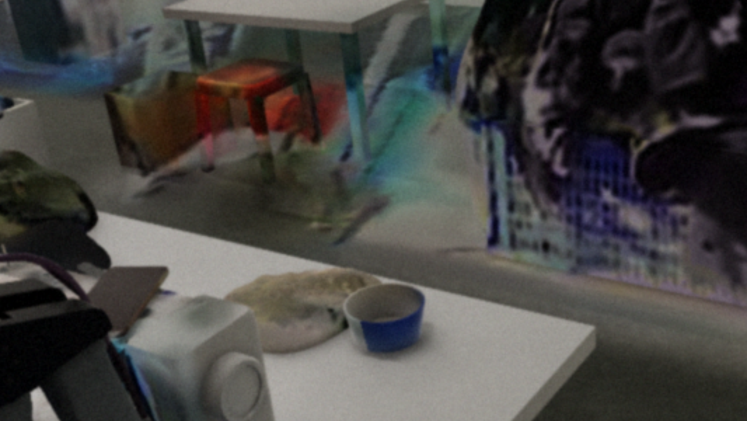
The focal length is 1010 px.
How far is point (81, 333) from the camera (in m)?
0.78
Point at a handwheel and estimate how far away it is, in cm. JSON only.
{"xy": [234, 375], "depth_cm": 107.9}
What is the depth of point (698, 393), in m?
2.59
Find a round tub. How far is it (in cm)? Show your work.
Location: (401, 308)
Opposite edges: (346, 318), (422, 318)
Apparent size = 422 − 346 = 76 px
Physical size ≈ 11.0 cm
Distance from the camera = focal length × physical size ÷ apparent size = 1010 × 11.0 ÷ 76 = 146.2 cm
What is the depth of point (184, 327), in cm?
109.6
